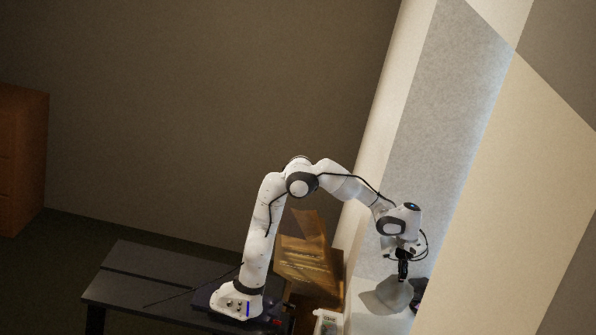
The point at 547,215 and the grey cap at 385,303: which is further from the camera? Answer in JSON. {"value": "grey cap at 385,303"}
If I'm looking through this camera, how far away is the point at 555,43, in mm? Answer in JSON. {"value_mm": 1145}
quick q: the point at 552,24 under 500 mm from the cam? Answer in JSON. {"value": false}
The point at 538,233 or the point at 461,267, which one's closer? Answer in JSON. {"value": "point at 538,233"}
camera to the point at 579,202 distance pls
Measure in mm. Answer in JSON. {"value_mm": 905}
From the camera's point of view, is the point at 515,188 more than 820 mm away? Answer in JSON. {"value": true}
